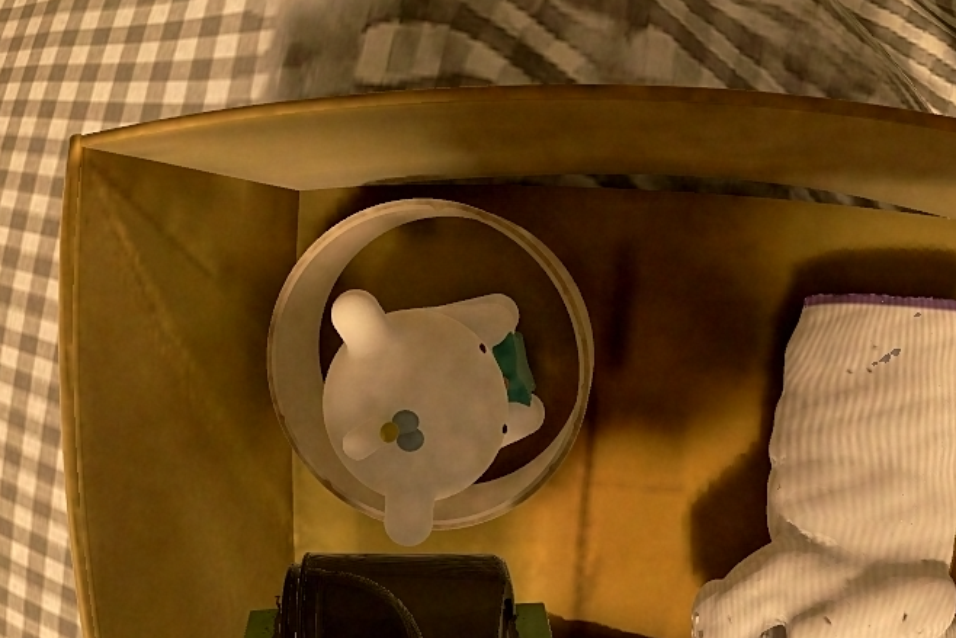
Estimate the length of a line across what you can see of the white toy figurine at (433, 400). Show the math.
True size ≈ 5.1 cm
Edge pixels: (429, 534), (436, 306)
Size in pixels = √((436 − 429)² + (534 − 306)²) = 228 px
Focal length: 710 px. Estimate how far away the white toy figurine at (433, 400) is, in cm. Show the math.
Distance from the camera = focal length × true size / size in pixels = 710 × 5.1 / 228 = 15.9 cm
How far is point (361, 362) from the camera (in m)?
0.15
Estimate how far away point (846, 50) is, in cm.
18.9
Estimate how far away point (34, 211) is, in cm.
27.6
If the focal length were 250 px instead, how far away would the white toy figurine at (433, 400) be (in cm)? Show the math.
Distance from the camera = focal length × true size / size in pixels = 250 × 5.1 / 228 = 5.6 cm
